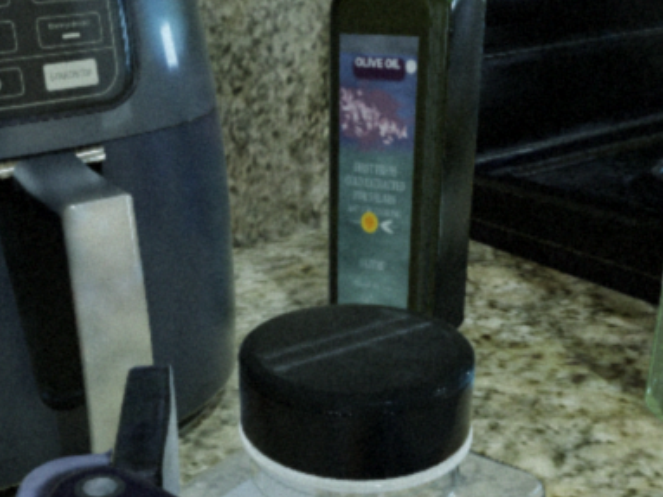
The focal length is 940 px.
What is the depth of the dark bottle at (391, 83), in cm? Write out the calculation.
Actual size ≈ 9.1 cm
Endpoints: (329, 79), (479, 90)
Apparent size = √((479 − 329)² + (90 − 79)²) = 150 px
Distance from the camera = focal length × actual size / apparent size = 940 × 9.1 / 150 = 57.0 cm
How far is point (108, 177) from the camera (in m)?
0.403
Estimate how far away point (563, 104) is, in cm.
82.4
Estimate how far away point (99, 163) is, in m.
0.401
